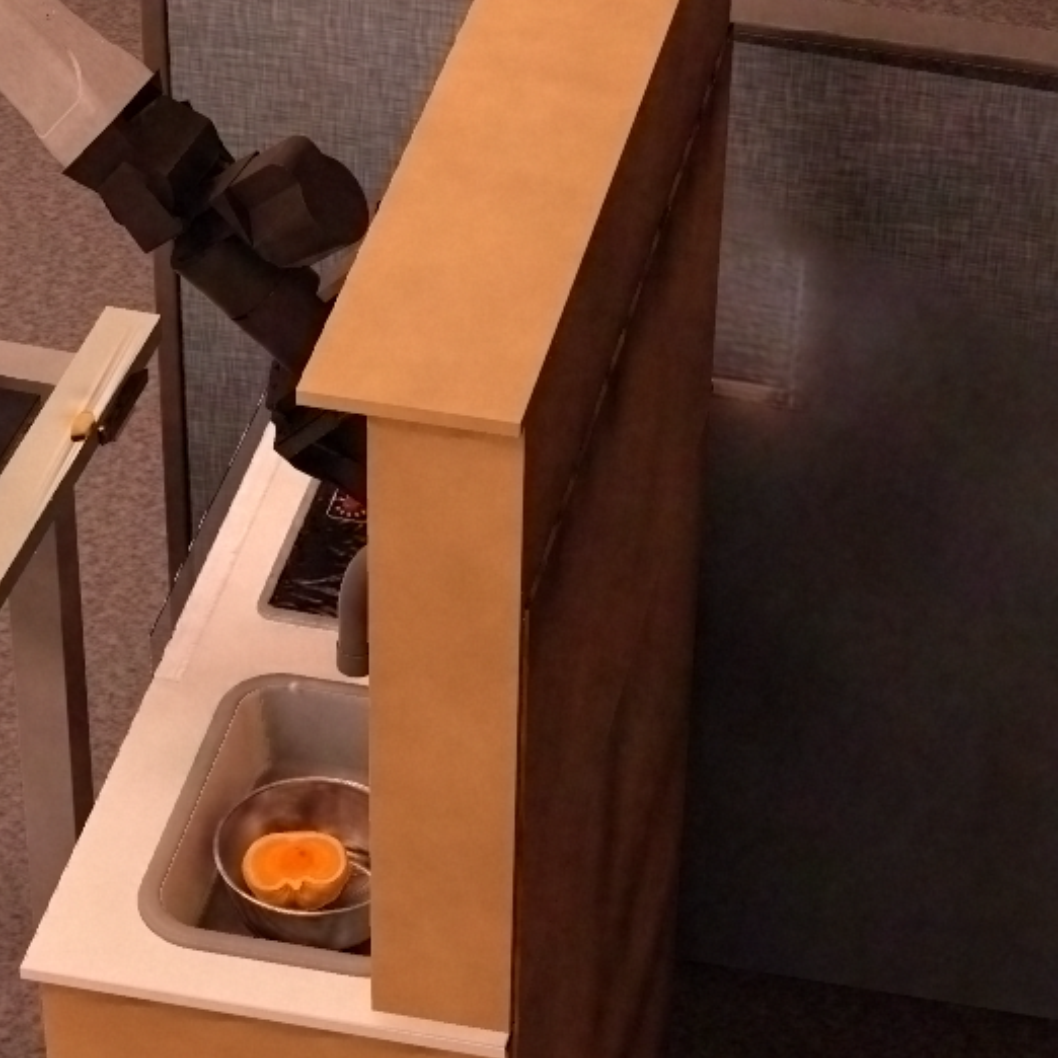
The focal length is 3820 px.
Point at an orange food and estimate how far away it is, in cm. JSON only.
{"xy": [278, 866], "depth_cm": 227.6}
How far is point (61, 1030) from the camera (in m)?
2.20
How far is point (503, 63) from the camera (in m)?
2.11
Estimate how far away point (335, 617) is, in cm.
240.7
